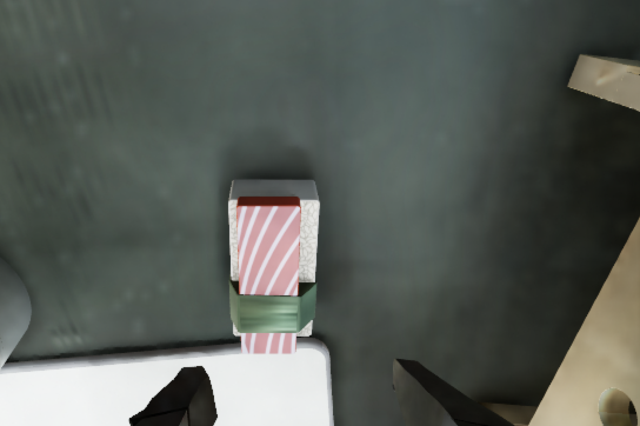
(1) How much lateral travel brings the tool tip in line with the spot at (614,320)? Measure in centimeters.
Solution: 10.7 to the right
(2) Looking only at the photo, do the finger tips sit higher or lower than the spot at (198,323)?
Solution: lower
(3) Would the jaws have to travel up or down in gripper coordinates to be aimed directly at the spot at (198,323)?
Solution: down
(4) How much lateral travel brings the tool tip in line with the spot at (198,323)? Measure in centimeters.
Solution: 4.9 to the left
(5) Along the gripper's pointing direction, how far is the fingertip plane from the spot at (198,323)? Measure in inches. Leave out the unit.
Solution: 3.4
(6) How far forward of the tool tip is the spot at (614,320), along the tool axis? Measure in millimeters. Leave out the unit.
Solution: 10
